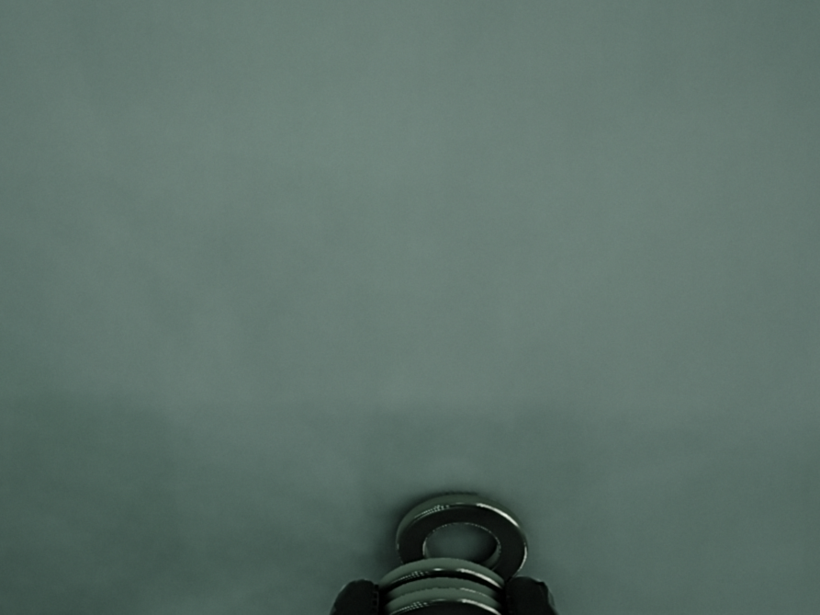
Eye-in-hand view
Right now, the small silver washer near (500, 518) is 0.6 in from the gripper tips.
